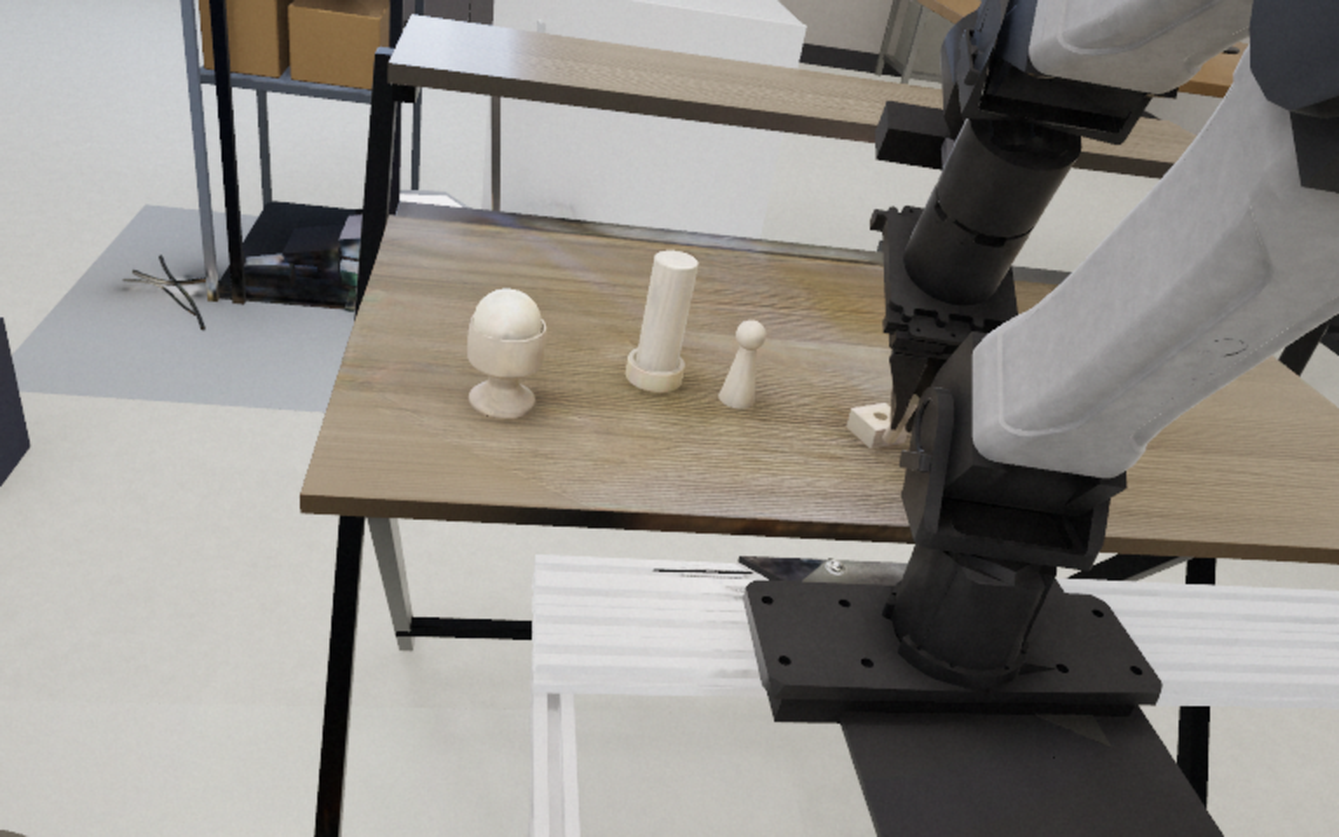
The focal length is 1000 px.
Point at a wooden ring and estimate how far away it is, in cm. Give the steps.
Pixel: (635, 372)
Opposite edges: (625, 367), (682, 378)
Size in pixels = sqrt((682 - 625)^2 + (378 - 367)^2) = 58 px
Actual size ≈ 3.9 cm
Distance from the camera = focal length * actual size / size in pixels = 1000 * 3.9 / 58 = 67.2 cm
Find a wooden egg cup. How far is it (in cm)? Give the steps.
Pixel: (502, 361)
Opposite edges: (474, 366), (536, 371)
Size in pixels = sqrt((536 - 474)^2 + (371 - 366)^2) = 62 px
Actual size ≈ 3.8 cm
Distance from the camera = focal length * actual size / size in pixels = 1000 * 3.8 / 62 = 61.3 cm
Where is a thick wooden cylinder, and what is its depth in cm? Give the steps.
Pixel: (673, 314)
Opposite edges: (656, 371), (678, 251)
Size in pixels = sqrt((678 - 656)^2 + (371 - 251)^2) = 122 px
Actual size ≈ 8.1 cm
Distance from the camera = focal length * actual size / size in pixels = 1000 * 8.1 / 122 = 66.4 cm
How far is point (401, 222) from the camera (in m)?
0.860
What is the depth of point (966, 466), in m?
0.414
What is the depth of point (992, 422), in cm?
39.7
